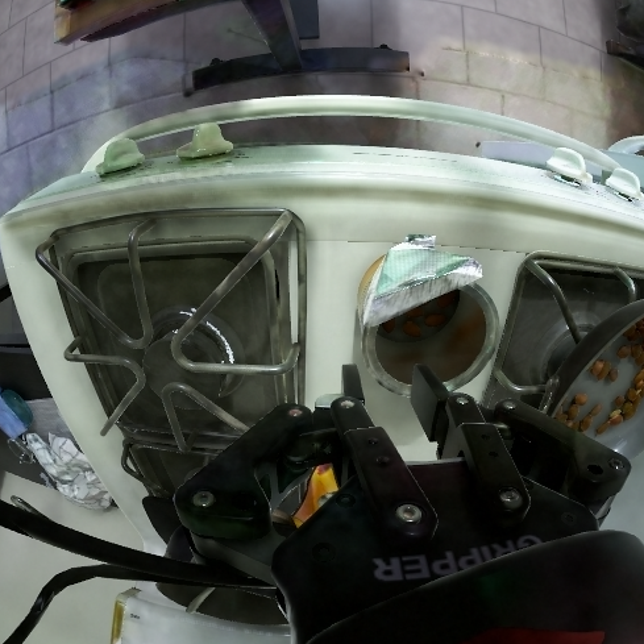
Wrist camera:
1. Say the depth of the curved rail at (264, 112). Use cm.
29.9
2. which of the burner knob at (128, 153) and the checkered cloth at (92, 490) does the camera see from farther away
checkered cloth
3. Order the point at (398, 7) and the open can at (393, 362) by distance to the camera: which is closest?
open can at (393, 362)
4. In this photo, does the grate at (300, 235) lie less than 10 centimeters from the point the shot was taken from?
nope
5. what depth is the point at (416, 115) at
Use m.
0.297
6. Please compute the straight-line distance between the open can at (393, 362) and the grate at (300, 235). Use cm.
10.9
